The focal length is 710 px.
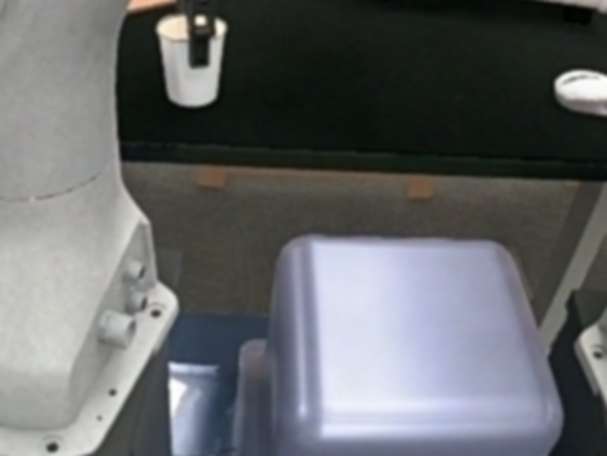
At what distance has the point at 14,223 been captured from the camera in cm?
40.2

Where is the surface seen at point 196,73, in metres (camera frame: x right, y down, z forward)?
(-0.113, -0.164, 0.737)

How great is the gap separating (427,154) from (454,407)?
1.103ft

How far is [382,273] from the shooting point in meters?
0.554

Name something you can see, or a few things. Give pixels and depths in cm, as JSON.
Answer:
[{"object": "white computer mouse", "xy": [598, 102], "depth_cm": 82.3}]

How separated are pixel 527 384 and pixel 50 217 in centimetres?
34.1

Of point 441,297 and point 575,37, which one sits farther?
point 575,37

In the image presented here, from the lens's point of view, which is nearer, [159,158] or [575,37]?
[159,158]

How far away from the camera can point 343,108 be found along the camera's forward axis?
788mm

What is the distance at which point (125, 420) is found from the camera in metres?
0.444

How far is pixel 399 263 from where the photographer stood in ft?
1.850

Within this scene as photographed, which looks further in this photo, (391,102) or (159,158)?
(391,102)

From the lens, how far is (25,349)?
0.397 m

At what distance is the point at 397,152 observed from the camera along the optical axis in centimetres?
73.4

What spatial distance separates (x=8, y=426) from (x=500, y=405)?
0.325m

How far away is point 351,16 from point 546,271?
0.733 metres

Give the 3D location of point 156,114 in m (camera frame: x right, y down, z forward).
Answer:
(-0.158, -0.123, 0.746)

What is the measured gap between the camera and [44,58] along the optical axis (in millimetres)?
337
